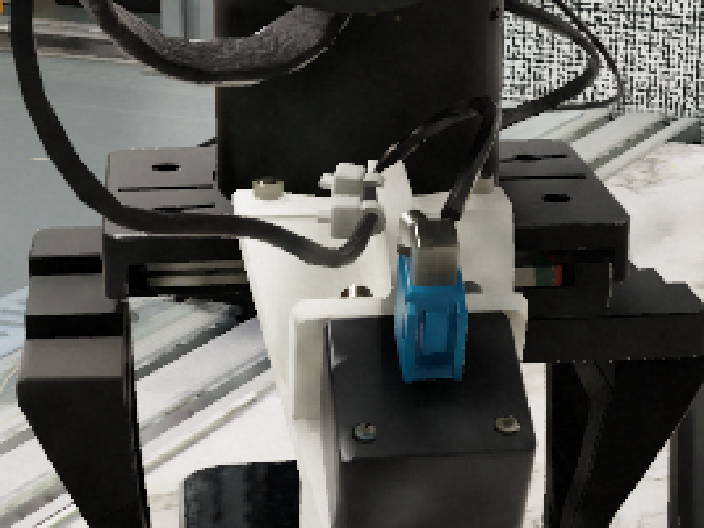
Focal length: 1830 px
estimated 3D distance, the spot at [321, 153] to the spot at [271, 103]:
1.3 centimetres
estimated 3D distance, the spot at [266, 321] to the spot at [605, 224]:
7.2 centimetres
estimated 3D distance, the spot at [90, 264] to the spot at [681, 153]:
54.1 centimetres
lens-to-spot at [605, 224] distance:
34.8 centimetres
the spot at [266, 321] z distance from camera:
31.8 centimetres
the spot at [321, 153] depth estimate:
34.4 centimetres
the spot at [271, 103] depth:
34.5 centimetres
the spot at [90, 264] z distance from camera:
38.8 centimetres
